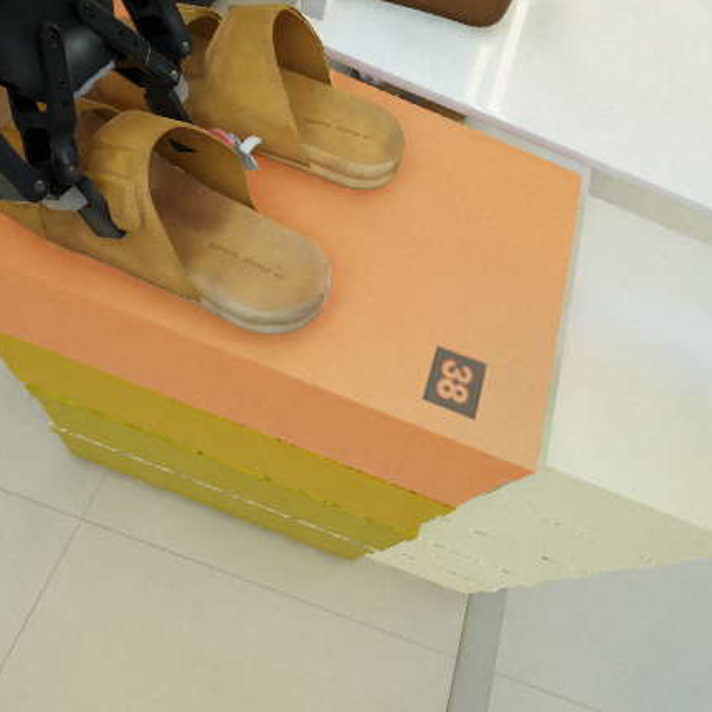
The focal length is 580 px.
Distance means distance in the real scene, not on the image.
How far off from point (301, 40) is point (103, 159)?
188mm

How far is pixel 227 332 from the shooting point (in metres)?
0.36

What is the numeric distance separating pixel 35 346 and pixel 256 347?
0.727ft

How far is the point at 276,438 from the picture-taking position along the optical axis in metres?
0.47

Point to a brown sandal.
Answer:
(243, 275)

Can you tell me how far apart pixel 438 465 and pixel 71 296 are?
265mm

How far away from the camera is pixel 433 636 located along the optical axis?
2.678 feet

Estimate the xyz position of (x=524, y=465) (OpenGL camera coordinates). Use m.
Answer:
(0.105, -0.068, -0.368)

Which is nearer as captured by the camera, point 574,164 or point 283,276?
point 283,276

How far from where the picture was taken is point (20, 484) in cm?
77.5

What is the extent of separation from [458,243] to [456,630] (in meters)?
0.61

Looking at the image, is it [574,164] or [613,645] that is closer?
[613,645]

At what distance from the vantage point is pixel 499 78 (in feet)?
1.67

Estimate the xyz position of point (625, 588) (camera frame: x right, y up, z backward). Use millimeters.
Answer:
(413, -357, -910)

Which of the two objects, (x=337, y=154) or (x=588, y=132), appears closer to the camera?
(x=337, y=154)

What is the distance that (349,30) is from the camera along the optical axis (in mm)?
490

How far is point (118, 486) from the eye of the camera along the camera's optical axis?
0.80m

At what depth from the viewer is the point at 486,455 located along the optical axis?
1.206 ft
